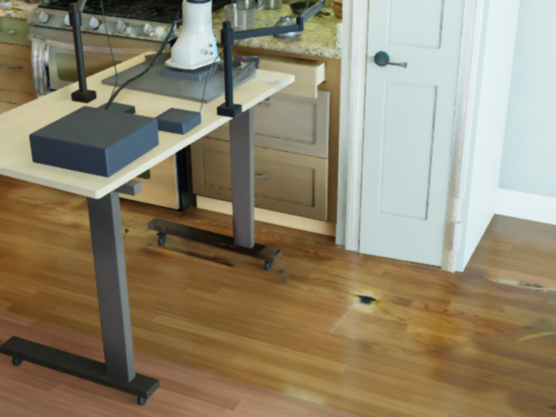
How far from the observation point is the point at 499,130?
3.961 m

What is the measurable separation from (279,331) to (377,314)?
1.317 ft

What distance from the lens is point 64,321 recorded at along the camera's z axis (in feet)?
11.288

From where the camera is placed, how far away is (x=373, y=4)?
11.144 ft

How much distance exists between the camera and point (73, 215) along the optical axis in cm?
426.2

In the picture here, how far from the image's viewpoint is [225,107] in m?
3.017

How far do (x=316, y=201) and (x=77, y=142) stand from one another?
153.1 cm

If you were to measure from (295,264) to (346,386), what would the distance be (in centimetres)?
85.9

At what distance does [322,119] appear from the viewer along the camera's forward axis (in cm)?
371.5

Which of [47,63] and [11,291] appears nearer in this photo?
[11,291]

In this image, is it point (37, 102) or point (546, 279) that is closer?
point (37, 102)

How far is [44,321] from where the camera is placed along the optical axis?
11.291 ft

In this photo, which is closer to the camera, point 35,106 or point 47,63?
point 35,106

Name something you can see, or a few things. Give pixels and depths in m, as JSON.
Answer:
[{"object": "stove grate", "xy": [142, 5], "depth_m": 4.105}, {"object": "white door", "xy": [400, 89], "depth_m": 3.512}, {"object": "drawer", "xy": [291, 186], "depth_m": 3.931}]

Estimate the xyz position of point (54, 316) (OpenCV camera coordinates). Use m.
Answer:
(-0.880, 0.425, 3.468)

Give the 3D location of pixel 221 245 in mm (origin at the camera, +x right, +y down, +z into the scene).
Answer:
(-243, 160, 3817)

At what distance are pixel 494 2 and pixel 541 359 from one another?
134.0 cm

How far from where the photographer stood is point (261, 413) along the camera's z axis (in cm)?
294.1
